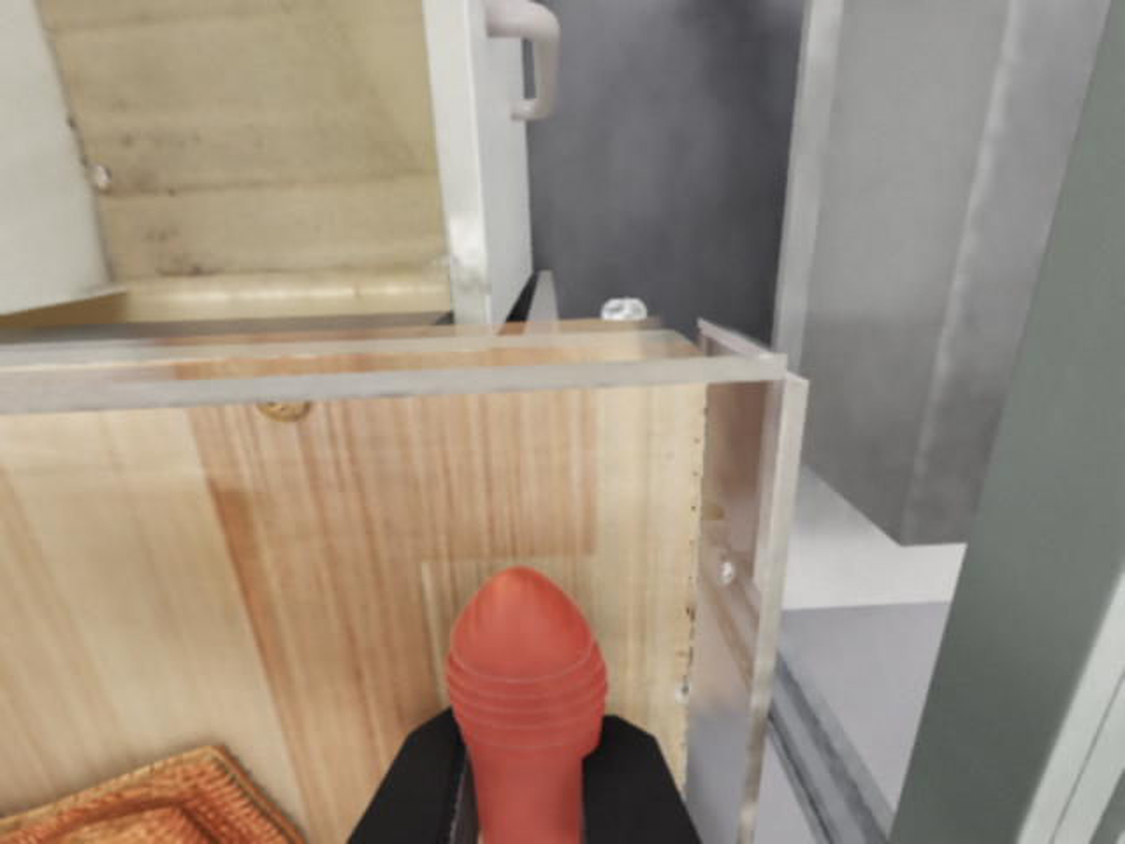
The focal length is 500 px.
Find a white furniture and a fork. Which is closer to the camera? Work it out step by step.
White furniture: pixel (463, 41), depth ≈ 12.3 cm
Fork: pixel (554, 665), depth ≈ 5.7 cm
Comparison: 5.7 < 12.3
Answer: fork
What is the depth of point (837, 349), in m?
0.365
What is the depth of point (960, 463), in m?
0.290
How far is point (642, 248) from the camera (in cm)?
55.4
